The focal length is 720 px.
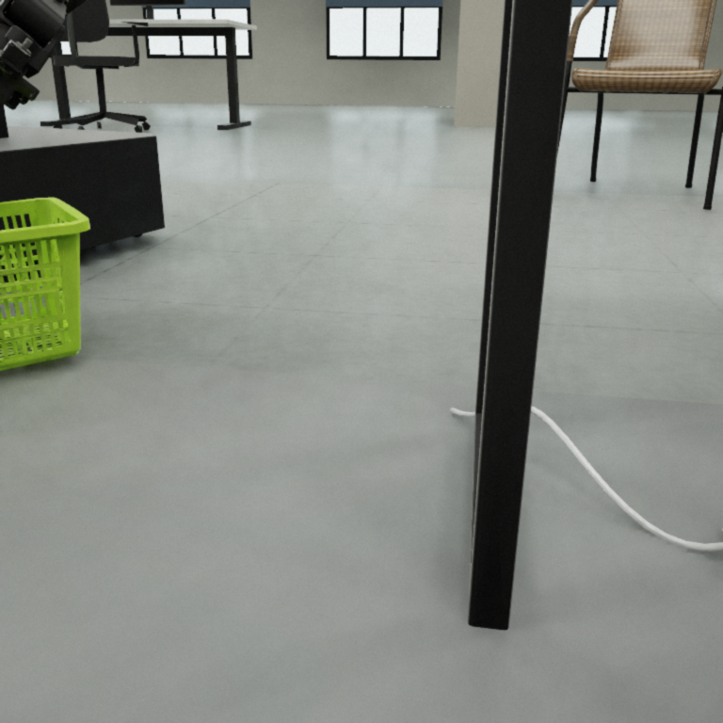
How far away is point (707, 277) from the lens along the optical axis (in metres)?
1.466

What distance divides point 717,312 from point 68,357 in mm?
1060

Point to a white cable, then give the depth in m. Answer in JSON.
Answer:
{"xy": [567, 441], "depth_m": 0.696}

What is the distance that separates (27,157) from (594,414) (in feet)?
3.613

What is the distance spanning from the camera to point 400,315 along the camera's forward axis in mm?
1211

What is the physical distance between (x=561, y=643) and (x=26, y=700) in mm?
360

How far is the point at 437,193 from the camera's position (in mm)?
2490

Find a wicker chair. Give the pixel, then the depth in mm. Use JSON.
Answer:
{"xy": [621, 72], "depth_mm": 2239}

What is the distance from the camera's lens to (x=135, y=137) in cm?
157.2

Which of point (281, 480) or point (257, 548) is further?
point (281, 480)

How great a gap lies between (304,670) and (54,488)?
34.5cm

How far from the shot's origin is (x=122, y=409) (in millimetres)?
861

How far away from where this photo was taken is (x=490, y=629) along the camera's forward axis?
52.4cm

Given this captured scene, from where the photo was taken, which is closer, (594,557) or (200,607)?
(200,607)

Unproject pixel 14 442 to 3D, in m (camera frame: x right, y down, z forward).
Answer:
(-0.377, 0.088, 0.782)

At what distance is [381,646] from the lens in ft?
1.665

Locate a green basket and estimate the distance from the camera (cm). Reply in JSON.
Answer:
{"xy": [59, 232], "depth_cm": 89.2}

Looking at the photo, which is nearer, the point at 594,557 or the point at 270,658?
the point at 270,658

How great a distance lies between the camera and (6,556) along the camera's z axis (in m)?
0.598

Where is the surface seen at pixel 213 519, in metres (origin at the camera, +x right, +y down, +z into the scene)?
(-0.134, 0.143, 0.651)
